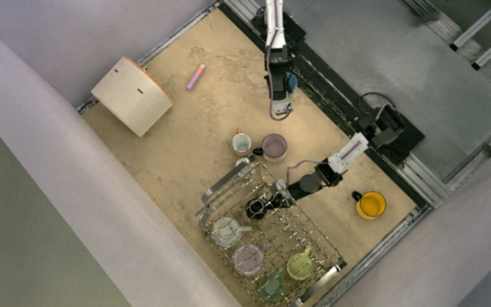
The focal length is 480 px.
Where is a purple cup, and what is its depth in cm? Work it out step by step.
Location: (275, 149)
Opposite edges: (262, 140), (282, 159)
Span in the image = √((282 - 262)² + (159 - 140)²) = 28 px
Actual span ≈ 10.0 cm
Distance = focal length × actual span / span in the image = 480 × 10.0 / 28 = 171.4 cm
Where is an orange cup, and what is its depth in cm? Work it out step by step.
Location: (243, 145)
Opposite edges: (237, 153), (245, 134)
Span in the image = √((245 - 237)² + (153 - 134)²) = 21 px
Actual span ≈ 7.6 cm
Distance = focal length × actual span / span in the image = 480 × 7.6 / 21 = 173.7 cm
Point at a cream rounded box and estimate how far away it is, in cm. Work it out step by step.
Location: (142, 107)
Opposite edges: (109, 70), (159, 118)
Span in the image = √((159 - 109)² + (118 - 70)²) = 69 px
Actual span ≈ 23.8 cm
Distance = focal length × actual span / span in the image = 480 × 23.8 / 69 = 165.6 cm
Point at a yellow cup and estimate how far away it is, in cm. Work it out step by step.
Location: (368, 208)
Opposite edges: (356, 204), (386, 205)
Span in the image = √((386 - 356)² + (205 - 204)²) = 30 px
Actual span ≈ 9.8 cm
Distance = focal length × actual span / span in the image = 480 × 9.8 / 30 = 156.8 cm
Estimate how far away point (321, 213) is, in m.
1.74
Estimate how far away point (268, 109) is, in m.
1.85
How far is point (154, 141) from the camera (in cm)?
183.8
